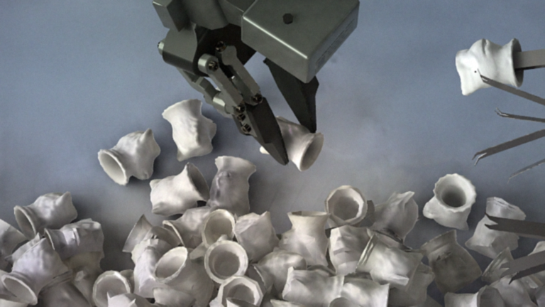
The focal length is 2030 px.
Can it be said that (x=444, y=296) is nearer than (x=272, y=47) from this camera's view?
No

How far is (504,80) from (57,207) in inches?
11.45

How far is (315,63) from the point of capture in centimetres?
103.9

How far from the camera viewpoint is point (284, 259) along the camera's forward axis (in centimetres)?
113.9

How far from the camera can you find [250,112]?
111.8 centimetres

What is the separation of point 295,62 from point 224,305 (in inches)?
6.25

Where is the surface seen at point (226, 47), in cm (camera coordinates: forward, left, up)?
(107.4, 2.4, 5.6)

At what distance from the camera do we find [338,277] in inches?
44.27

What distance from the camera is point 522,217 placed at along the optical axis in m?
1.190

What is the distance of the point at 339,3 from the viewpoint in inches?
41.09

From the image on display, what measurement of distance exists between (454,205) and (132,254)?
0.633 ft

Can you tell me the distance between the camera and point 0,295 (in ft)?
3.759

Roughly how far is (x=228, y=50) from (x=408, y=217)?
0.575ft

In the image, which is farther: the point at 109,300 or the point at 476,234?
the point at 476,234

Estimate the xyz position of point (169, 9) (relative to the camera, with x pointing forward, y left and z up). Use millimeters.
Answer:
(1055, 53, 75)

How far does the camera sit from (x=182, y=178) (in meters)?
1.180

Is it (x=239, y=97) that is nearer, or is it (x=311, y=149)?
(x=239, y=97)

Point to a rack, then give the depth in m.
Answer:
[521,228], 0.984 m
